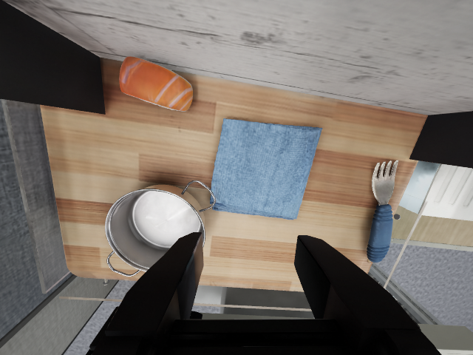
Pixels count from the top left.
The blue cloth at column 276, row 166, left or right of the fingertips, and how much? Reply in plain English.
Compared with the fingertips, the blue cloth sits off to the side by 3.6 cm to the right.
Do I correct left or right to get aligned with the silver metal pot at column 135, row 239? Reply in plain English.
With the gripper as reference, the silver metal pot sits to the left.
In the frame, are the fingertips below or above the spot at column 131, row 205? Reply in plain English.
In the frame, the fingertips are below the spot at column 131, row 205.
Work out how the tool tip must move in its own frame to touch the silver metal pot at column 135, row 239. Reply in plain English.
The fingertips will meet the silver metal pot at column 135, row 239 after a gripper-frame move of 12.6 cm to the left, 5.8 cm down and 8.4 cm forward.
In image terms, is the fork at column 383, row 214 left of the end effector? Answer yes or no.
No
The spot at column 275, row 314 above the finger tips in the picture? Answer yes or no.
No.
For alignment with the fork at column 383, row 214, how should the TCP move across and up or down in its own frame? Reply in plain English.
The in-plane displacement from the gripper axis to the fork at column 383, row 214 amounts to 16.4 cm to the right and 2.9 cm down.
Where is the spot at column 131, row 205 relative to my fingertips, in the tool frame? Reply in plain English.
In the gripper's own frame, the offset from the fingertips to the spot at column 131, row 205 is 12.5 cm to the left, 1.6 cm down and 8.8 cm forward.
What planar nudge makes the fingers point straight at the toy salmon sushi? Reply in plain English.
Centering the claw on the toy salmon sushi means moving it 6.1 cm to the left and 10.1 cm up.
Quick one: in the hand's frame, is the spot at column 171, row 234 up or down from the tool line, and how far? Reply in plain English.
In the gripper's frame, the vertical correction needed to align with the spot at column 171, row 234 is 5.5 cm down.
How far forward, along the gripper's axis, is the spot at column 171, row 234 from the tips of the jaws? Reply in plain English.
The remaining forward travel before the fingers are even with the spot at column 171, row 234 is 9.0 cm.
